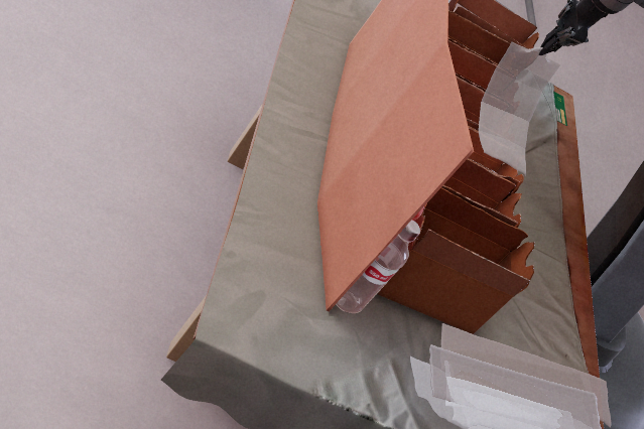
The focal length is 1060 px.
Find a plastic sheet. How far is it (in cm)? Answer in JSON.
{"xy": [525, 89], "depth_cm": 208.5}
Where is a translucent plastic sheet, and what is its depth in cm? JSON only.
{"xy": [578, 407], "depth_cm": 194.3}
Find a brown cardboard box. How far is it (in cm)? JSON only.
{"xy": [474, 187], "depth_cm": 201.2}
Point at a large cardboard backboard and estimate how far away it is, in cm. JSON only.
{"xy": [414, 80], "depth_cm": 176.7}
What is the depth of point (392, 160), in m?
1.754
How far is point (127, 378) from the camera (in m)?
2.118
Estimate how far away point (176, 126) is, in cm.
266.8
